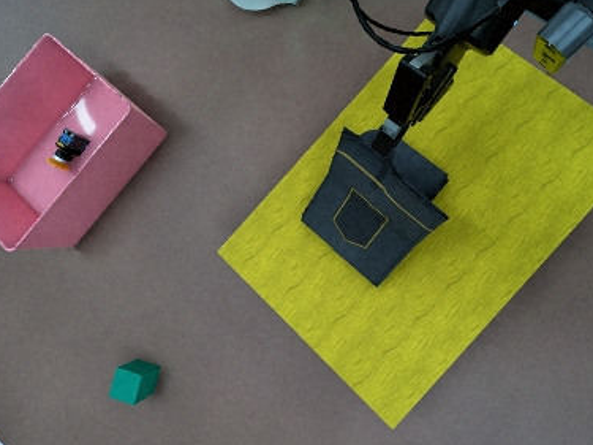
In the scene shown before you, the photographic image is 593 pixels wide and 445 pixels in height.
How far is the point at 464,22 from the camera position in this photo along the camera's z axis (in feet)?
0.813

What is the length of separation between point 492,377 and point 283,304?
13.73 inches

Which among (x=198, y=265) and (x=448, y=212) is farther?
(x=198, y=265)

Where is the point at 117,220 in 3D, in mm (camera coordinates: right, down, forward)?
(-343, -3, 680)

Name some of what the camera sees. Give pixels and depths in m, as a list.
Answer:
- green cube (136, 382): 0.574 m
- denim trousers (399, 205): 0.366 m

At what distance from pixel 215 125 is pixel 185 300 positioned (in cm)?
33.4

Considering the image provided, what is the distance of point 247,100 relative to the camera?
2.106 feet

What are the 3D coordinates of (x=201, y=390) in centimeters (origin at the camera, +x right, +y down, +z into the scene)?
(-16.3, 29.6, 59.8)

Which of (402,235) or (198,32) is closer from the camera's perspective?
(402,235)

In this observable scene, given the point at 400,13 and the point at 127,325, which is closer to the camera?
the point at 400,13

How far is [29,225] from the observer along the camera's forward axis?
0.672 m

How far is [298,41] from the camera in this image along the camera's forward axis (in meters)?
0.630

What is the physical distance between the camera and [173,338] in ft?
2.044

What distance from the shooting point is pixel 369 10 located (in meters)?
0.601

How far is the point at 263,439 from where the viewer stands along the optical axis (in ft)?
1.840

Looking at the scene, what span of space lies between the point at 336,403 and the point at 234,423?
0.181 metres

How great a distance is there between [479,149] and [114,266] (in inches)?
26.72

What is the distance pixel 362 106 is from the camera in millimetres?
494
